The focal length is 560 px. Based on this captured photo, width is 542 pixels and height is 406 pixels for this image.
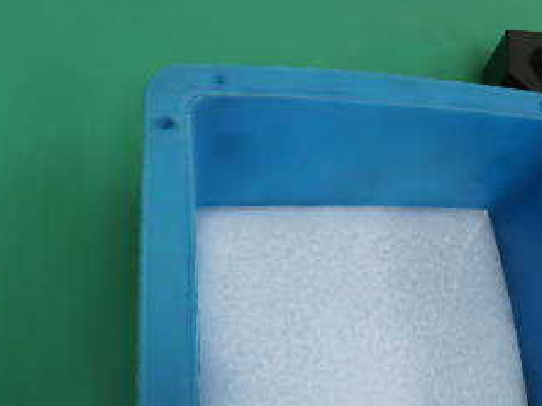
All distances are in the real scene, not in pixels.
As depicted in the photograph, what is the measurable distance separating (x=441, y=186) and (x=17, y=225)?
0.250 meters

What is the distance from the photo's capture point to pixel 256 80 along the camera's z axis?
25.2 cm

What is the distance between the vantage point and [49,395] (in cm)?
26.0

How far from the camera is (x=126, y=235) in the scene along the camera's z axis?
12.38 inches

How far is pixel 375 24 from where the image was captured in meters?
0.447

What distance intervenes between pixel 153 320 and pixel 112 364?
0.348 ft

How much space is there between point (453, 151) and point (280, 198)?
100 millimetres

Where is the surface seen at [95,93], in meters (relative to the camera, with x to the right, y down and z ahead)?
(-0.117, -0.076, 0.365)

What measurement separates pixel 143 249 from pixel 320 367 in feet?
0.423

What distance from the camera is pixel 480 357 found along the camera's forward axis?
0.981 feet

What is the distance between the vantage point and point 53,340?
0.904 ft

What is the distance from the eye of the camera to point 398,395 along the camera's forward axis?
0.280 meters

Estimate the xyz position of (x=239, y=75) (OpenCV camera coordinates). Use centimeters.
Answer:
(-1.3, -5.8, 25.2)

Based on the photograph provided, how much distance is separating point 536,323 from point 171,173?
21.9 centimetres

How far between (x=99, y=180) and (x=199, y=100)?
0.120m

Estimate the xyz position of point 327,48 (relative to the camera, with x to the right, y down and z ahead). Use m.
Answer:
(0.046, -0.119, 0.422)

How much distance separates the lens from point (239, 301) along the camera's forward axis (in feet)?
0.959

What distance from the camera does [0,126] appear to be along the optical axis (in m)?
0.341
